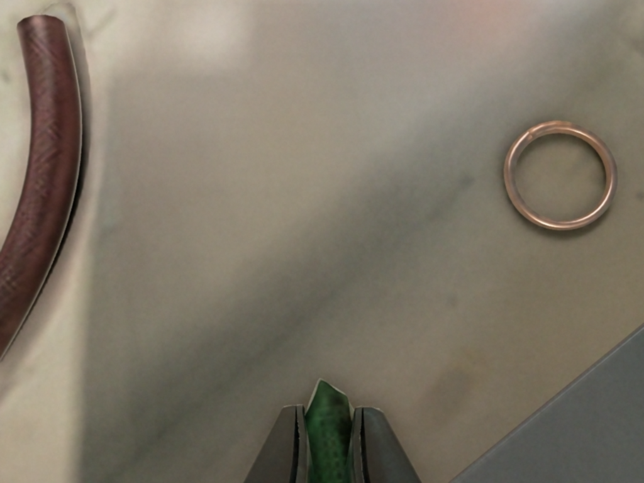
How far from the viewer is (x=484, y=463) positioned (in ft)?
0.343

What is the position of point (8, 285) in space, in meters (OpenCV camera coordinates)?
(-0.057, 0.008, 0.106)

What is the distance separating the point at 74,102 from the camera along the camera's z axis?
11.3 centimetres

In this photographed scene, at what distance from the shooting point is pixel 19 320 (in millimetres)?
109

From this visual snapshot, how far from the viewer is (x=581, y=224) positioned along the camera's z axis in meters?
0.107

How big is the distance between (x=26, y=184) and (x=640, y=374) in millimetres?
117

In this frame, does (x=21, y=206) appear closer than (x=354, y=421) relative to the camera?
No

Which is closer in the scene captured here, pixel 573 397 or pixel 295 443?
pixel 295 443

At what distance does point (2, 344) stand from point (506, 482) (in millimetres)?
95

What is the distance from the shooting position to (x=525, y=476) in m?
0.104

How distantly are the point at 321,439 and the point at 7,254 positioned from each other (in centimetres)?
6.6

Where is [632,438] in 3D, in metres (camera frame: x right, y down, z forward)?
(0.055, 0.035, 0.104)

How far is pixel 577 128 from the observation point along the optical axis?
109 millimetres

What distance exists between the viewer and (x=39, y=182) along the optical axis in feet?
0.353

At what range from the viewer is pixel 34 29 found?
0.111 metres

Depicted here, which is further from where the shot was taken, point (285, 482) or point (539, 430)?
point (539, 430)
